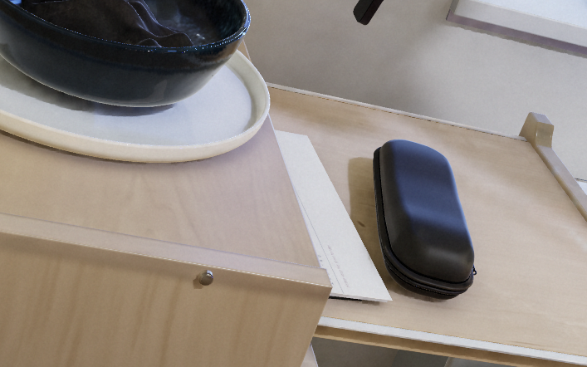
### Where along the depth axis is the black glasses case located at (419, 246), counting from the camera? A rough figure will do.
approximately 76 centimetres

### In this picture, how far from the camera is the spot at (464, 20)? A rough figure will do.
approximately 116 centimetres

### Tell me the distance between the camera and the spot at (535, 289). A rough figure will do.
approximately 84 centimetres

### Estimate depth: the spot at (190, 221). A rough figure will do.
approximately 70 centimetres

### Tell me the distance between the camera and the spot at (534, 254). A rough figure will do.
approximately 89 centimetres

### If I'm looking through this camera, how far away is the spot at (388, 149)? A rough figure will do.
approximately 89 centimetres

